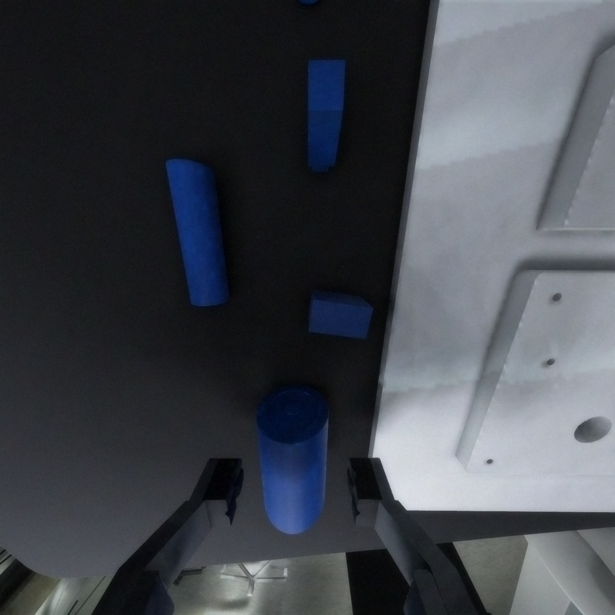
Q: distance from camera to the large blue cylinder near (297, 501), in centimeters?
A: 8.0 cm
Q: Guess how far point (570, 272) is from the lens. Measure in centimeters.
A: 6.9 cm
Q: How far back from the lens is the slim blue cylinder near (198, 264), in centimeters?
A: 6.9 cm
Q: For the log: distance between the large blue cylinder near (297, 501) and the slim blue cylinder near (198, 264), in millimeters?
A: 107 mm
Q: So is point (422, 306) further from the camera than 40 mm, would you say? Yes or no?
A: yes
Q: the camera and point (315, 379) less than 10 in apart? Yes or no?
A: yes
